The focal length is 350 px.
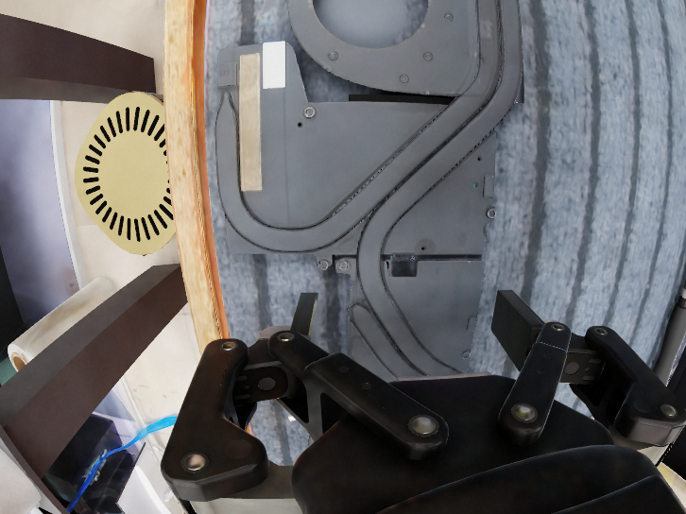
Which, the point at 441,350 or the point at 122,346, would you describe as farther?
the point at 122,346

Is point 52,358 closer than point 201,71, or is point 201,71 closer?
point 201,71

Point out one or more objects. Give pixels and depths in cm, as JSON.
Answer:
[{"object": "dark grey screwdriver", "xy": [677, 316], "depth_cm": 16.6}]

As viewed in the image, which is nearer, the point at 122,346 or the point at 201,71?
the point at 201,71

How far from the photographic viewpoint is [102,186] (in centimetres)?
49.7

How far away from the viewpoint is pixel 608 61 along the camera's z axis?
13.0 cm

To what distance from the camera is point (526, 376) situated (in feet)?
0.269

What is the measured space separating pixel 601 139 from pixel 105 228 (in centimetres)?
67.8

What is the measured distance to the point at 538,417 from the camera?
6.7cm

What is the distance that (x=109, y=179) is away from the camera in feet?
1.620

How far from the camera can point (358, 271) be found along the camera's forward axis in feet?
0.517

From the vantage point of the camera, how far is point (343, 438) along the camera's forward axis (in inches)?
2.90

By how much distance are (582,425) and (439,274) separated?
99mm

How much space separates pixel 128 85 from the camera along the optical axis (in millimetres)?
667

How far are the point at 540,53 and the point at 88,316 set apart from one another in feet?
2.862

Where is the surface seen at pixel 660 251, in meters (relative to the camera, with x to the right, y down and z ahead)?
(0.210, -0.003, 0.163)

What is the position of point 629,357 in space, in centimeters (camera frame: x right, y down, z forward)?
(9.8, 3.4, 8.8)

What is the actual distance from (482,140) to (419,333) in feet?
0.317
